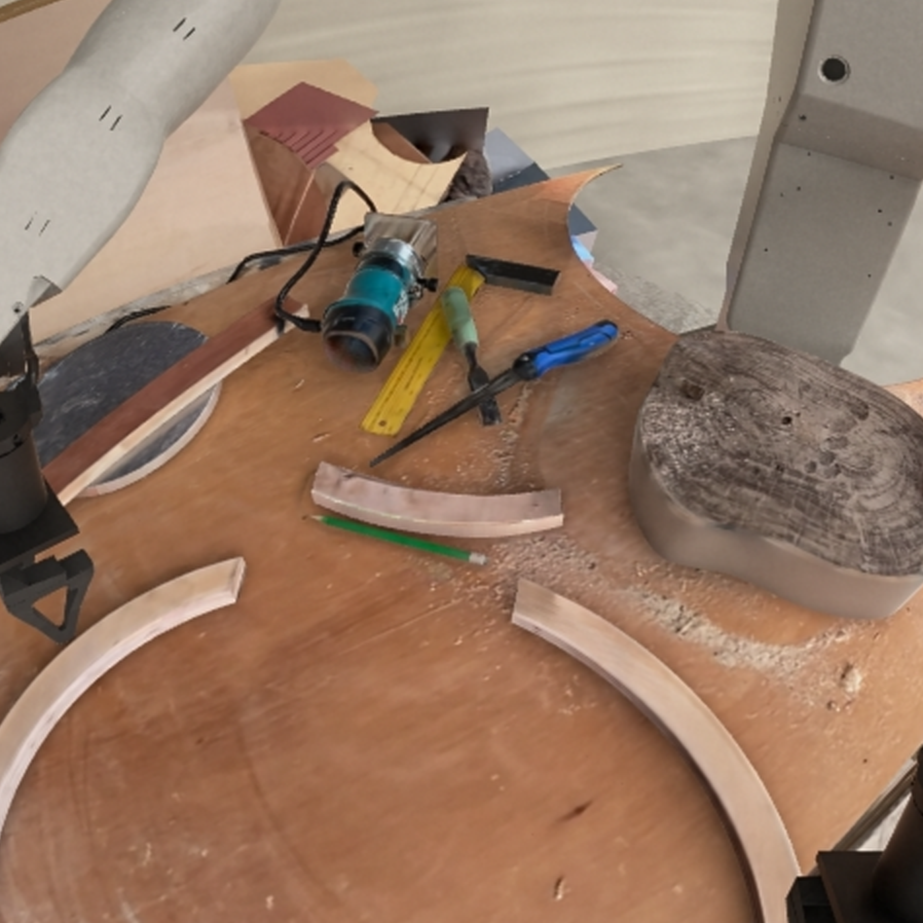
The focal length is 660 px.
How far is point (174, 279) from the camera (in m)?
1.22
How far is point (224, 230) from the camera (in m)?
1.24
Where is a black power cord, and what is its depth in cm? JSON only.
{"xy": [300, 324], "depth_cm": 64.5}
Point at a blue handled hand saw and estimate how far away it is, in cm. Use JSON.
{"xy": [604, 333], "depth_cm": 68.9}
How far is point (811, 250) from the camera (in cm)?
73.2
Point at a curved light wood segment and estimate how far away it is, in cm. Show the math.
Location: (474, 522)
Endpoints: (311, 490), (562, 519)
Size in pixels = √((562 - 311)² + (519 - 490)²) = 253 px
Actual size ≈ 21.3 cm
Depth = focal length × actual size / size in pixels = 660 × 21.3 / 253 = 55.6 cm
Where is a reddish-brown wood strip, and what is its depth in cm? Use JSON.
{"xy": [256, 335], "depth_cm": 64.5}
